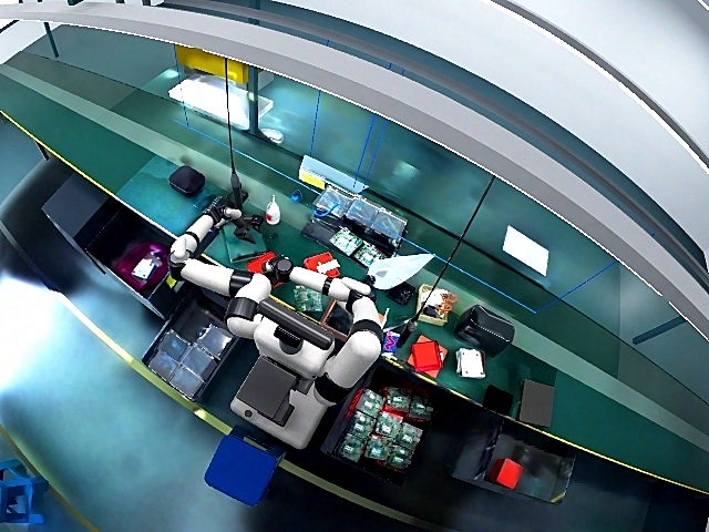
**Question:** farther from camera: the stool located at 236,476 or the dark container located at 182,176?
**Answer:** the dark container

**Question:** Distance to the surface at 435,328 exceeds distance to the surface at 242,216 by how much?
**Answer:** roughly 21 centimetres

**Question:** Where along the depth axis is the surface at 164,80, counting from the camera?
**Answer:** roughly 200 centimetres

